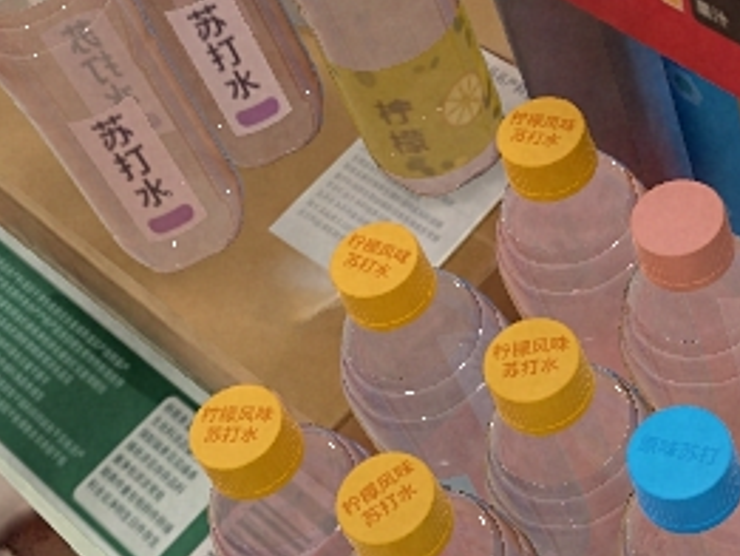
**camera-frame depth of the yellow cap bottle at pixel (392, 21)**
66.7 centimetres

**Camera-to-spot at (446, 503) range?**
51.8 centimetres

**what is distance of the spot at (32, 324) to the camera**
91.2 centimetres

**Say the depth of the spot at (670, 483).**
47.7 centimetres

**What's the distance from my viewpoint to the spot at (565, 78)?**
65.8 centimetres

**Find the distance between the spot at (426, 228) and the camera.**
74.9 centimetres

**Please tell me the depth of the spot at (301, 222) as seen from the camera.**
77.3 centimetres

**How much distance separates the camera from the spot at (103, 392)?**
87.2 centimetres

